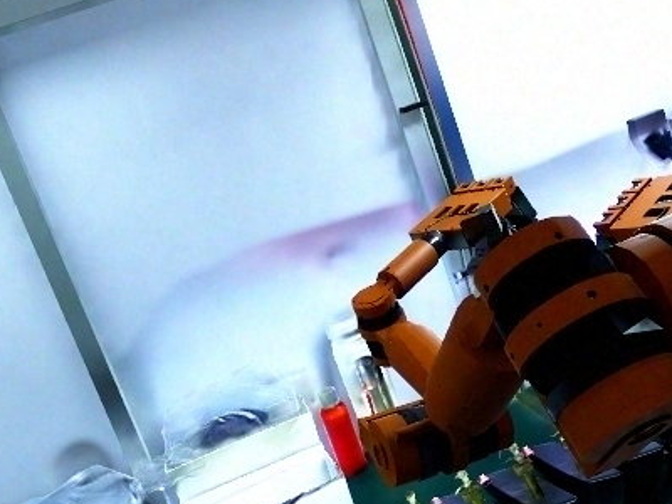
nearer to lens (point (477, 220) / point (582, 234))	point (582, 234)
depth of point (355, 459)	1.37 meters
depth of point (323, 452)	1.32 meters
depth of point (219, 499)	1.29 meters
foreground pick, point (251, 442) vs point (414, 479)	point (414, 479)
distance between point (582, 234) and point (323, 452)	0.84 meters
